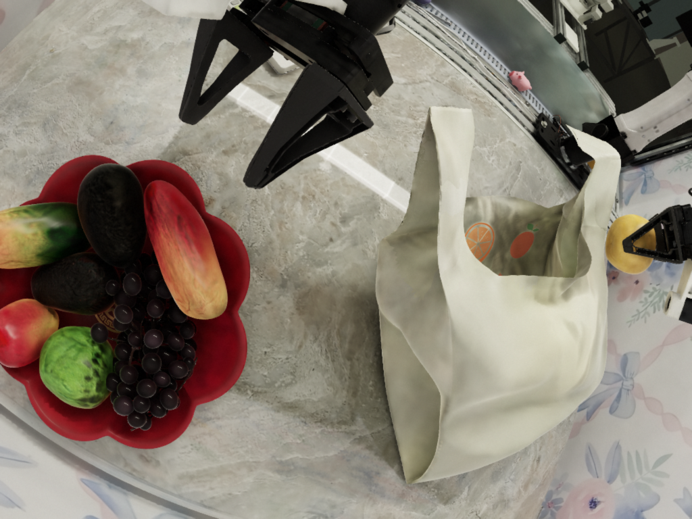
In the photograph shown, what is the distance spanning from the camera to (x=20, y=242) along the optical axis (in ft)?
0.579

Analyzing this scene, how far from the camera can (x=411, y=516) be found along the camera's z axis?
35.9 centimetres

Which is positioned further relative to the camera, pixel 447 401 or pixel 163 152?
pixel 163 152

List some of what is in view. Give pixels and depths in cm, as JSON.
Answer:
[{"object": "cream bag", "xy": [481, 294], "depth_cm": 22.7}, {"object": "dark purple grapes", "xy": [138, 281], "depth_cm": 23.2}, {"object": "dark avocado", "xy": [106, 230], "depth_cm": 21.5}, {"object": "yellow round fruit", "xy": [630, 261], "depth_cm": 31.5}, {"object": "green round fruit", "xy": [67, 349], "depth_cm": 19.7}]

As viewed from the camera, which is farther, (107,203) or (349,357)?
(349,357)

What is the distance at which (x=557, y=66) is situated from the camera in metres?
0.678

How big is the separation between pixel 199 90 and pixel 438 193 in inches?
7.50

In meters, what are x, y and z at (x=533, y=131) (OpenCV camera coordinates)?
(0.363, -0.248, 0.562)

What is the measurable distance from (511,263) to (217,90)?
415 millimetres

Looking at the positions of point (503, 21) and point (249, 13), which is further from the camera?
point (503, 21)

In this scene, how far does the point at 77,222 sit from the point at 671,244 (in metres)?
0.604

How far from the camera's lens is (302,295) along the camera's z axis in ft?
1.131

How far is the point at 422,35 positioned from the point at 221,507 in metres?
0.720

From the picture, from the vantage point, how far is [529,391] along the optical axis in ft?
0.872

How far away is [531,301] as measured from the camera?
0.246 meters

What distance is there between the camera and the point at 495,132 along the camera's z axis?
50.7 cm

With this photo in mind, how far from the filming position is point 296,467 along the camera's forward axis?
31.5 centimetres

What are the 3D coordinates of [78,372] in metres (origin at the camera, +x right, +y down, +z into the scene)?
(-0.201, 0.085, 0.192)
